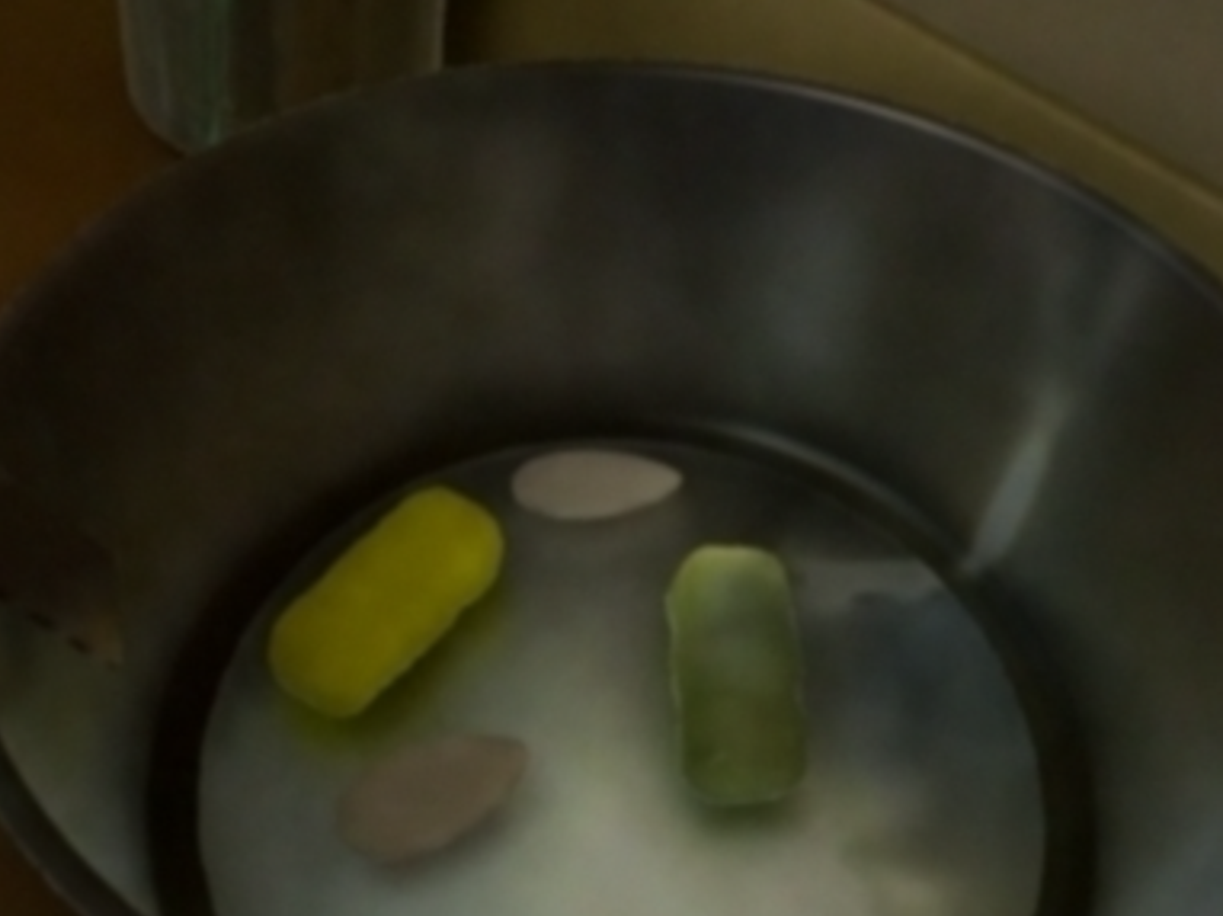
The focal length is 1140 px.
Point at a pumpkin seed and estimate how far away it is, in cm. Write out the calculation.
Location: (606, 472)
Edges: (512, 485), (677, 485)
Size in pixels = 677 - 512 = 165 px
Physical size ~ 1.7 cm
Distance from the camera = focal length * physical size / size in pixels = 1140 * 1.7 / 165 = 11.7 cm
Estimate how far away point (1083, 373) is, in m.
0.09
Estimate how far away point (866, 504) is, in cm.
11.8
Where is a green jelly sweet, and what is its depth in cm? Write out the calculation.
Location: (731, 594)
Edges: (673, 679), (803, 669)
Size in pixels = sqrt((803 - 673)**2 + (679 - 669)**2) = 130 px
Physical size ~ 1.1 cm
Distance from the camera = focal length * physical size / size in pixels = 1140 * 1.1 / 130 = 9.6 cm
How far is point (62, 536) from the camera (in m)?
0.07
